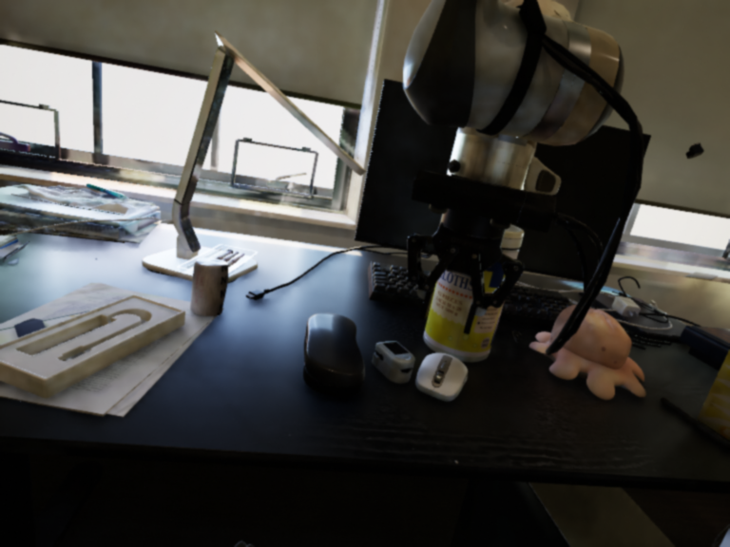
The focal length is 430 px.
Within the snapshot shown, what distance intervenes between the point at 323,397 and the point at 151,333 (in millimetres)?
233

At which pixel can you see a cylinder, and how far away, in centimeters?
(215, 272), 63.1 centimeters

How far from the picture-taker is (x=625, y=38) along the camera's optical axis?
1239mm

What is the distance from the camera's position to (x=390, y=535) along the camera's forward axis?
1.206 metres

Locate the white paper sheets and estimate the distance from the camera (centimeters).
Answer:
[142, 369], 49.2 centimeters

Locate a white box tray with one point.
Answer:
(68,360)

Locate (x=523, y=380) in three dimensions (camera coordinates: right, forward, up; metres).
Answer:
(0.232, 0.631, -0.157)

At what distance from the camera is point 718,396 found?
0.582 meters

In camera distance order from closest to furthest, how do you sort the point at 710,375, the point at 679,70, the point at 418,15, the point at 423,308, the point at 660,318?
the point at 423,308 → the point at 710,375 → the point at 660,318 → the point at 418,15 → the point at 679,70

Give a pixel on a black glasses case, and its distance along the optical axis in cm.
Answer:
(337,347), 53.4 cm

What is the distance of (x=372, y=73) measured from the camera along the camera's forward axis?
1.200m

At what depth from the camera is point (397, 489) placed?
4.493ft

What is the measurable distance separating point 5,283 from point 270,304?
15.28 inches

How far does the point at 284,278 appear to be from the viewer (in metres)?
0.867

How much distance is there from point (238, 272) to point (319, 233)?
475mm

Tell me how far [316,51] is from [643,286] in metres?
1.261

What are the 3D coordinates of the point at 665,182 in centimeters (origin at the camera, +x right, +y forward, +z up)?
(96.7, 138.5, 29.2)

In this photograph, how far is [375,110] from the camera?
117.9cm

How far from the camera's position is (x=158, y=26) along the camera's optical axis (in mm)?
1128

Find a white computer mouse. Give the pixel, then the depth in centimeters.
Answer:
(445,379), 54.6 centimeters

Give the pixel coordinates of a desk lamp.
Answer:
(163, 263)

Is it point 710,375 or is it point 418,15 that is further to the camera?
point 418,15

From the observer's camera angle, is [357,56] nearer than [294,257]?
No
